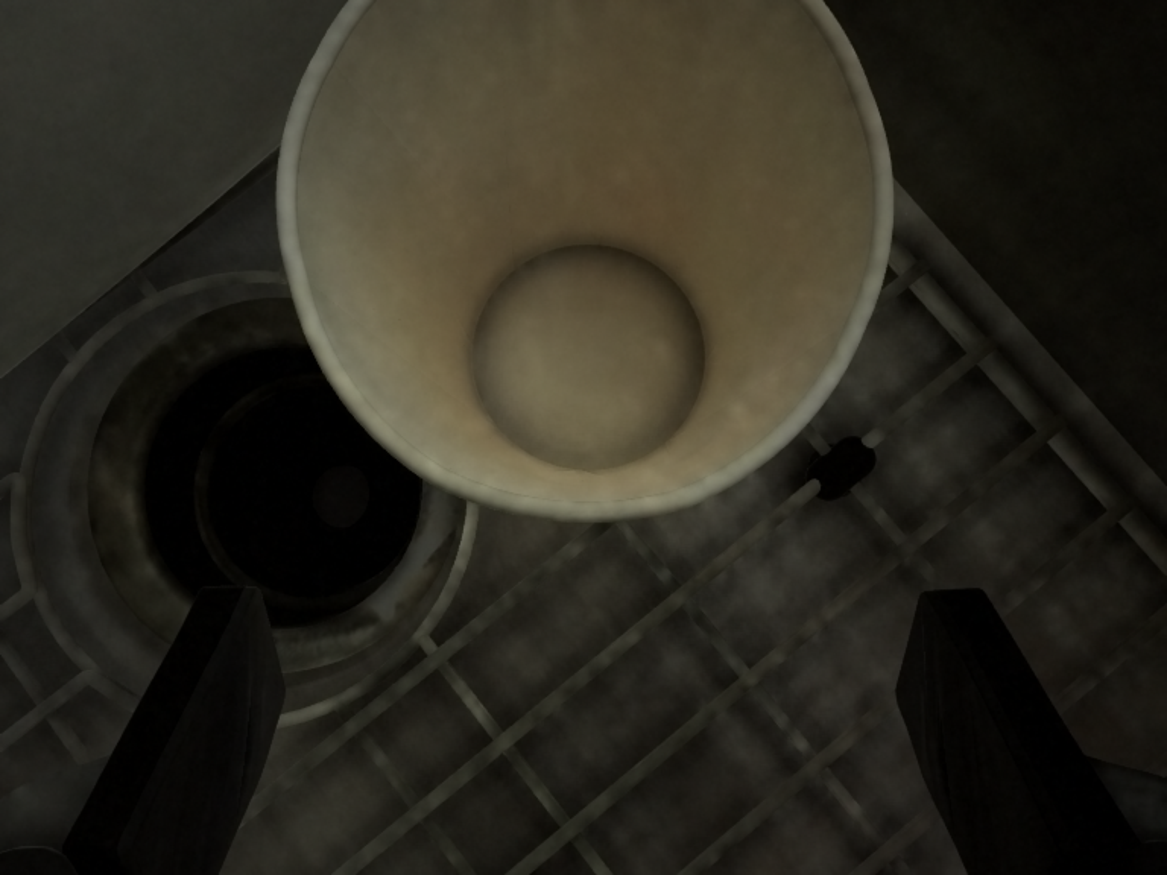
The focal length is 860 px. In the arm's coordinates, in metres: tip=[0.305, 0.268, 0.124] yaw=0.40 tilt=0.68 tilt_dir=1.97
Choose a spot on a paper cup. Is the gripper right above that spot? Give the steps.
Paper cup: at (686, 272)
Where the gripper would land: (589, 555)
Error right in the picture ≈ 0.024 m
Error up in the picture ≈ 0.070 m
Picture right, in the arm's axes = (cos(yaw), sin(yaw)) = (cos(0.40), sin(0.40)) = (0.921, 0.389)
Picture up, in the arm's axes = (-sin(yaw), cos(yaw)) = (-0.389, 0.921)
Move = error right · picture right + error up · picture up = 0.024 · (0.921, 0.389) + 0.070 · (-0.389, 0.921) = (-0.005, 0.074) m
Target = tip + move = (0.305, 0.268) + (-0.005, 0.074) = (0.300, 0.342) m
Distance to move = √((-0.005)² + 0.074²) = 0.074 m
Lined up (within 0.02 m)? 0.074 ≥ 0.02, so no
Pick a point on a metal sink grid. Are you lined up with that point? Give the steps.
Metal sink grid: at (841, 477)
Where the gripper would land: (589, 555)
Error right in the picture ≈ 0.065 m
Error up in the picture ≈ 0.020 m
Picture right, in the arm's axes = (cos(yaw), sin(yaw)) = (cos(0.40), sin(0.40)) = (0.921, 0.389)
Picture up, in the arm's axes = (-sin(yaw), cos(yaw)) = (-0.389, 0.921)
Move = error right · picture right + error up · picture up = 0.065 · (0.921, 0.389) + 0.020 · (-0.389, 0.921) = (0.052, 0.044) m
Target = tip + move = (0.305, 0.268) + (0.052, 0.044) = (0.357, 0.312) m
Distance to move = √(0.052² + 0.044²) = 0.068 m
Lined up (within 0.02 m)? 0.068 ≥ 0.02, so no
